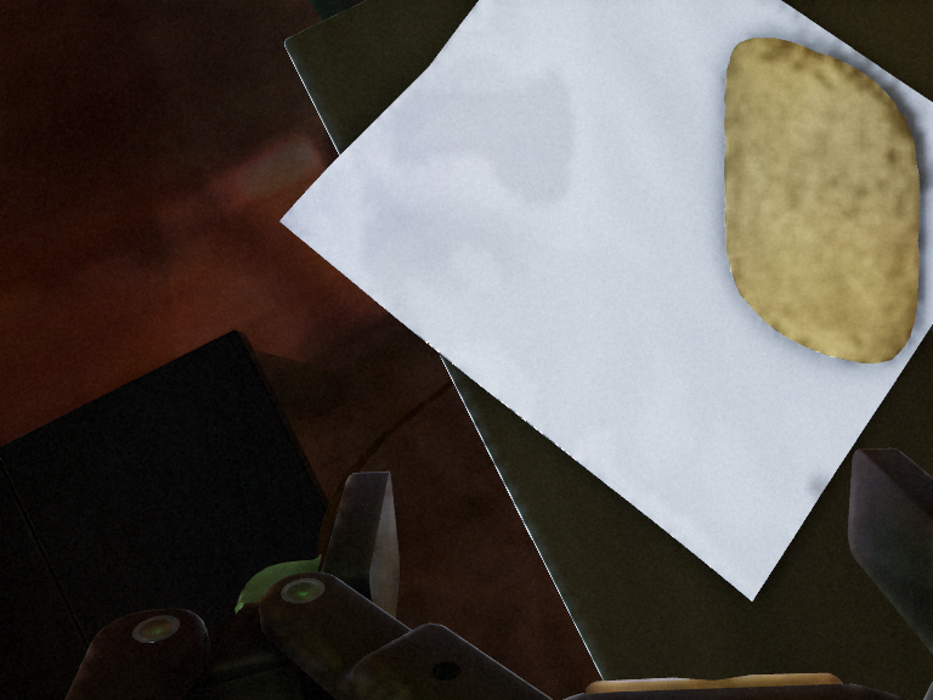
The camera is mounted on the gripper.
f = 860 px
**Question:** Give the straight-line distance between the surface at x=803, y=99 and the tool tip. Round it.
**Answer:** Roughly 7 in.

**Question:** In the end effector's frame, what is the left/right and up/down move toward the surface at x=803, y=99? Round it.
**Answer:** The gripper should go 3 in right and 3 in up.

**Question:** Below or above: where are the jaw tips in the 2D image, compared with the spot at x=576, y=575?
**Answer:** The jaw tips appear above the spot at x=576, y=575 in the 2D image.

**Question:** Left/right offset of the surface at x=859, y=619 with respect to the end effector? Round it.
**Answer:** Roughly 4 in right for the surface at x=859, y=619.

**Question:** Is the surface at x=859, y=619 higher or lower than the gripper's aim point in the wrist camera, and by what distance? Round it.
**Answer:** Roughly 3 in down.

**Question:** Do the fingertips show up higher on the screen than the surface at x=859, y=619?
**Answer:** Yes.

